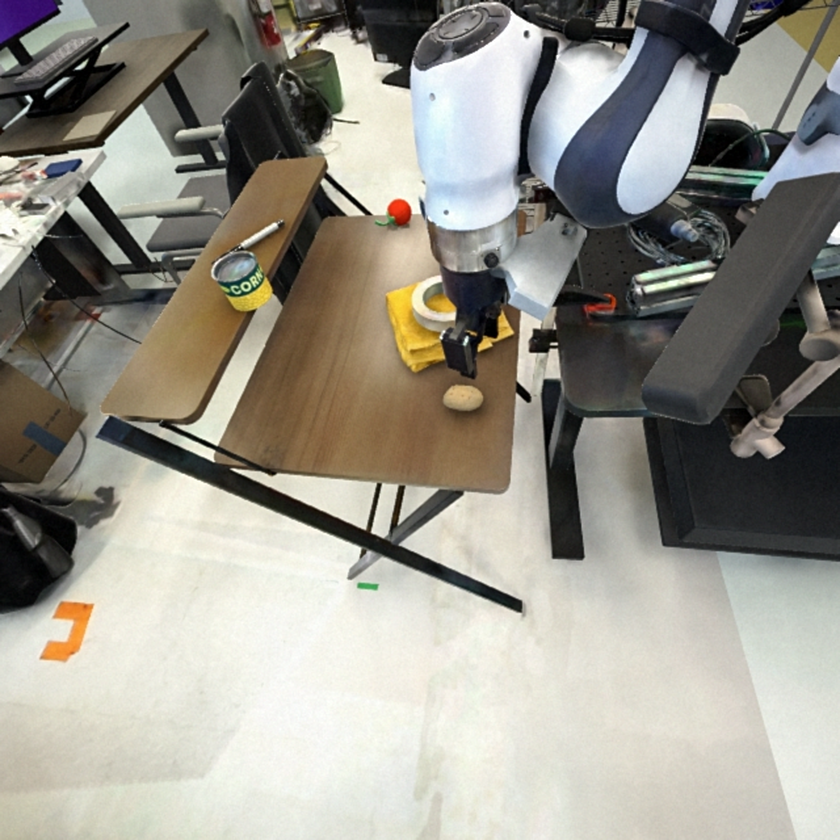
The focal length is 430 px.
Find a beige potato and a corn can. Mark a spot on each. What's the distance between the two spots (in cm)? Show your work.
Beige potato: pixel (466, 398), depth: about 62.0 cm
Corn can: pixel (240, 292), depth: about 61.4 cm
Difference in the image plane: about 35.3 cm
Depth difference = 62.0 - 61.4 = 0.6 cm
Distance = sqrt(difference in the image plane^2 + depth difference^2) = sqrt(35.3^2 + 0.6^2) = 35.3 cm
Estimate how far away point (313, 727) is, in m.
1.053
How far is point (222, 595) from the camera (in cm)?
126.4
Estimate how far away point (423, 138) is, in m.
0.340
